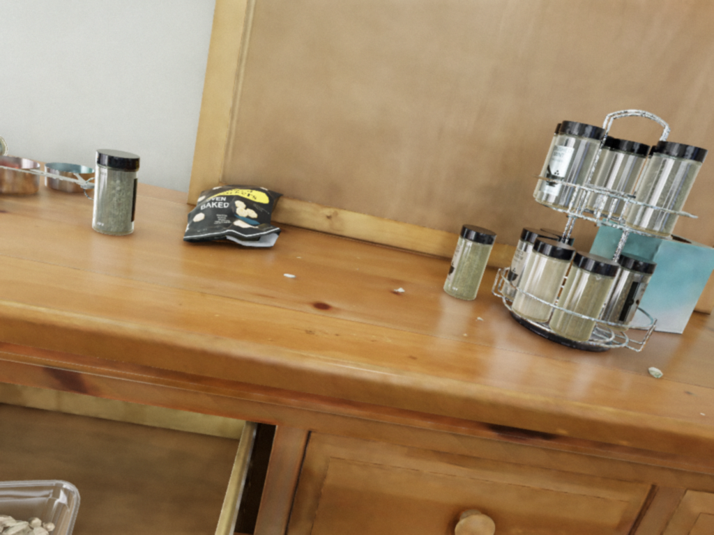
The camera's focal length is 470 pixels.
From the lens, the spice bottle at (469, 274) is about 596 mm away.
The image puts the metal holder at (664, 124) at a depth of 491 mm.
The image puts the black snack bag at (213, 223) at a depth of 596 mm.
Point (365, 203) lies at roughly 752 mm from the camera.
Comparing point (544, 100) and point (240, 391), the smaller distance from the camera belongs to point (240, 391).
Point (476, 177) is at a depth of 753 mm.
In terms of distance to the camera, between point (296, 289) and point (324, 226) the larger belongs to point (324, 226).
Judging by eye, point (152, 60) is 770 mm from the camera.
